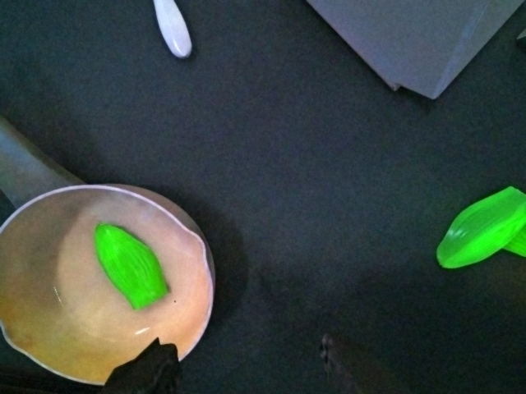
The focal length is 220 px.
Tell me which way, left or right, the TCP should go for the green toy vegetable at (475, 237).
I'd say right.
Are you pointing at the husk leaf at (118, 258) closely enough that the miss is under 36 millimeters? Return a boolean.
false
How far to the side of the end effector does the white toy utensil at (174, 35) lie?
0.043 meters to the left, more or less.
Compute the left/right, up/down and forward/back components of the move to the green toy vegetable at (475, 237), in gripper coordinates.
You'd move 0.143 meters to the right, 0.019 meters up and 0.063 meters forward.
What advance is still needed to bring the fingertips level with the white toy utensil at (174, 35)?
0.062 meters from the fingertips.
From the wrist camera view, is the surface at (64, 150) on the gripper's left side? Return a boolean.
true
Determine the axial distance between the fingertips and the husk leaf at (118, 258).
About 0.053 meters.
